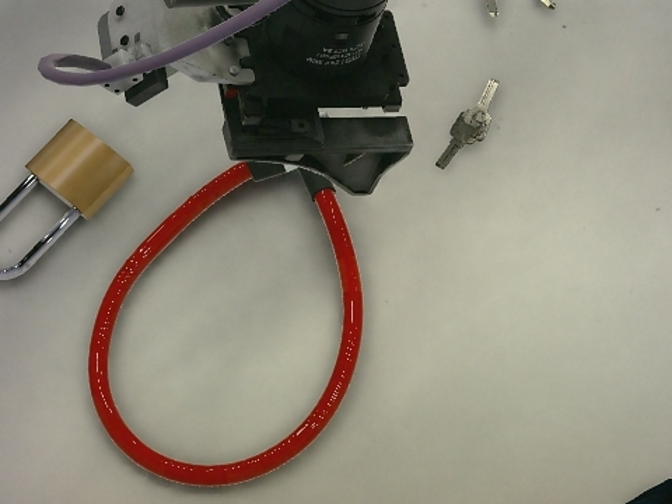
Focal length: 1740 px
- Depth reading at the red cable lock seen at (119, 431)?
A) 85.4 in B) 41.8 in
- B
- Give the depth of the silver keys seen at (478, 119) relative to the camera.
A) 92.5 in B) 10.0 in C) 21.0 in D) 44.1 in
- D
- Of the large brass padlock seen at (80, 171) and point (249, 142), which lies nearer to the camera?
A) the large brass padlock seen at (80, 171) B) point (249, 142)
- B
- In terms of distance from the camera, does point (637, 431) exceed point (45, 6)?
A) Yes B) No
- B
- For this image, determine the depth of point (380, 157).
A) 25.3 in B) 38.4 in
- B
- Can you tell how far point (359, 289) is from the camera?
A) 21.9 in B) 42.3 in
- B
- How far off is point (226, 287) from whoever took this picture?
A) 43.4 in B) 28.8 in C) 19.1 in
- A
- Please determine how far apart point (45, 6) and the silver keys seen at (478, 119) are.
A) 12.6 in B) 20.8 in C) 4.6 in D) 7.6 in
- A
